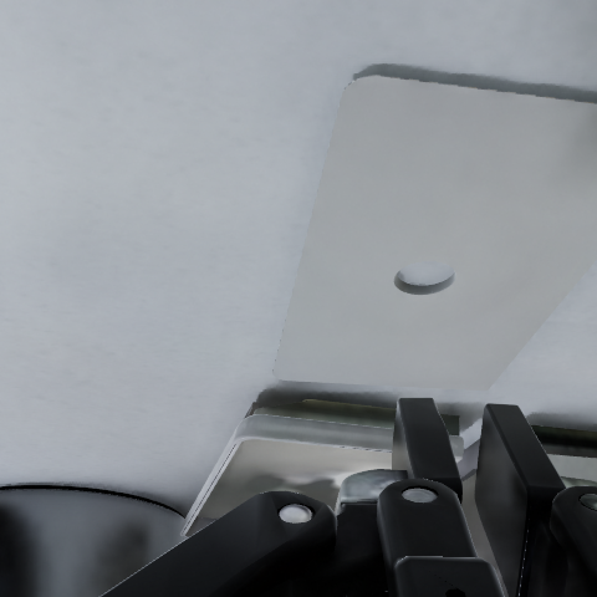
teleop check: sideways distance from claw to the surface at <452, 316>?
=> 2.0 centimetres right.
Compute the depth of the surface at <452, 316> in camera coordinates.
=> 29.1 centimetres.
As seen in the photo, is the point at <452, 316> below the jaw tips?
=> No.
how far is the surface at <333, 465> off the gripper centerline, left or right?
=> 1.8 centimetres left.
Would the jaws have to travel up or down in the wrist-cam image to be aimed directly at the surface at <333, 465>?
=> Down.
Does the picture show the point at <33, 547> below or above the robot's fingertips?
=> Below.
